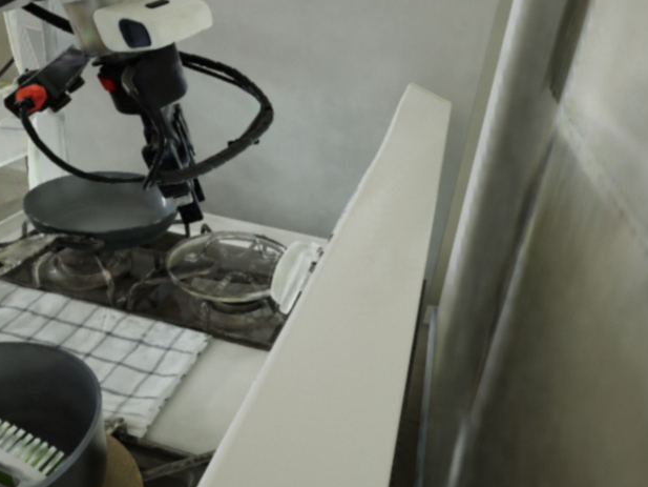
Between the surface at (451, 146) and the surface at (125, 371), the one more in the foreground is the surface at (125, 371).
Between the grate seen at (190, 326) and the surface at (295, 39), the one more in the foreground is the grate seen at (190, 326).
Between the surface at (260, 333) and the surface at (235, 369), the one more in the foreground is the surface at (235, 369).
